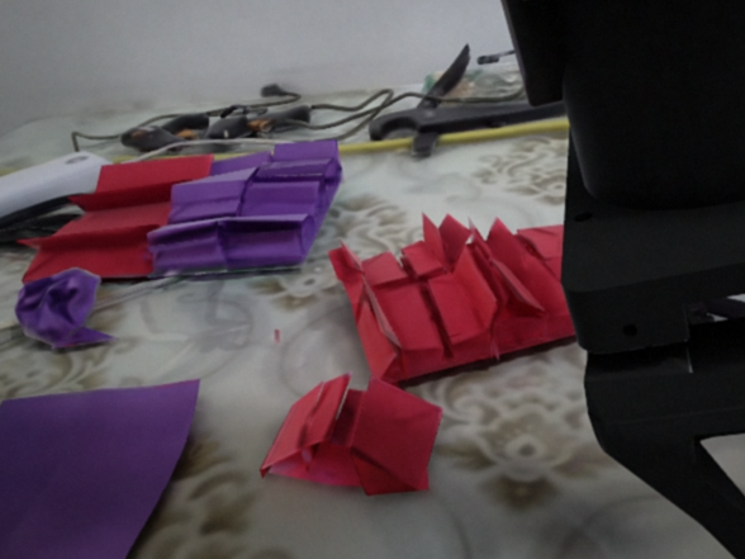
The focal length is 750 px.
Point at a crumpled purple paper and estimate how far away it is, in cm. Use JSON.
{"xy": [61, 316], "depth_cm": 45.5}
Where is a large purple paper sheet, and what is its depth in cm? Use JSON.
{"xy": [67, 454], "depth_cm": 37.4}
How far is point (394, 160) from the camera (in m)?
0.698
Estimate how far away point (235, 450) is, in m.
0.360
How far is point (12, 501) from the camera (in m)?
0.349
